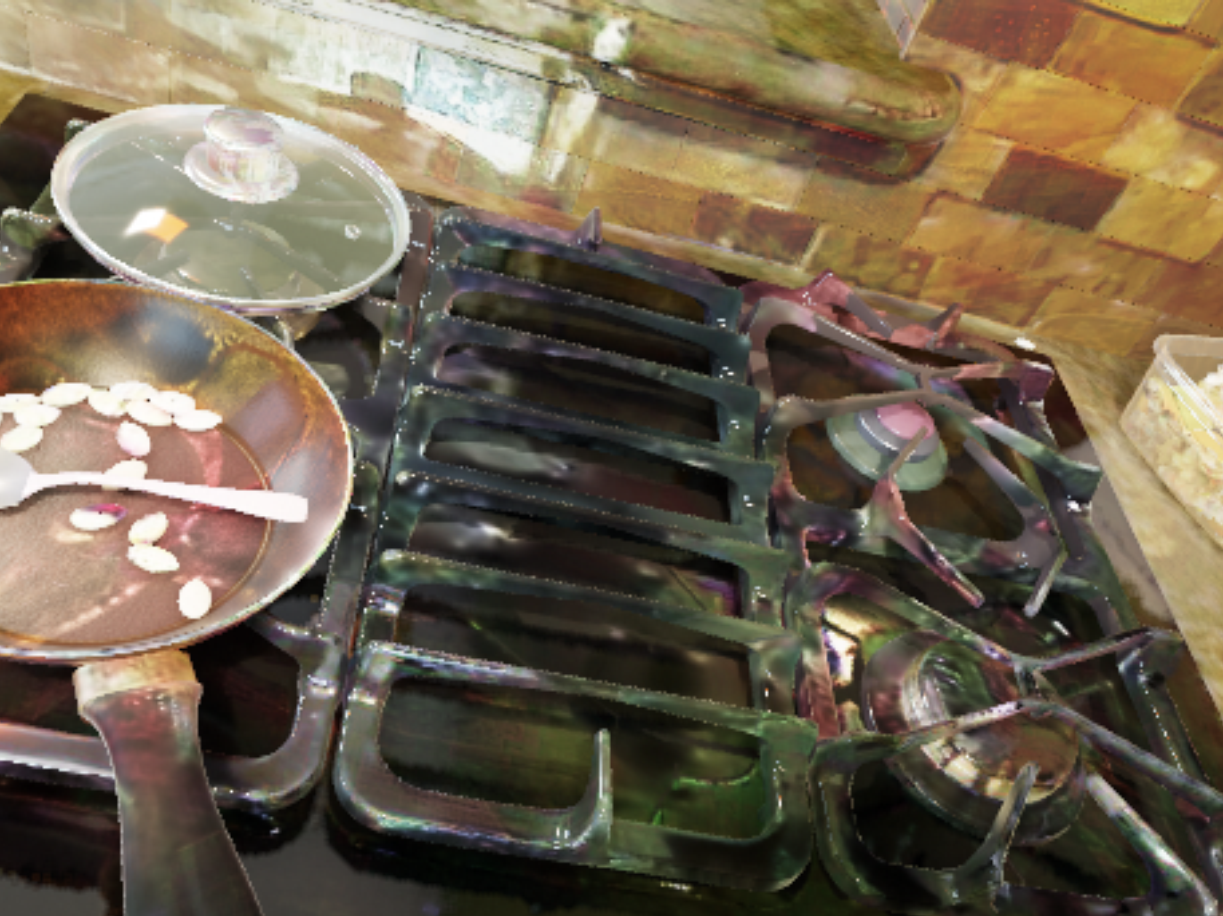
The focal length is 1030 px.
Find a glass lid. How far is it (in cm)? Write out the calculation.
Pixel: (338, 234)
Endpoints: (59, 156), (402, 257)
Size in the image = sqrt((402 - 59)^2 + (257 - 156)^2) = 358 px
True size: about 19.1 cm
Depth = focal length * true size / size in the image = 1030 * 19.1 / 358 = 55.0 cm
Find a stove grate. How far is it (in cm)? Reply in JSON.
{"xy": [370, 670], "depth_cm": 42.8}
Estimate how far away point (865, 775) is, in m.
0.512
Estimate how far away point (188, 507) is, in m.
0.438
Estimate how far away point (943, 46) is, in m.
0.699
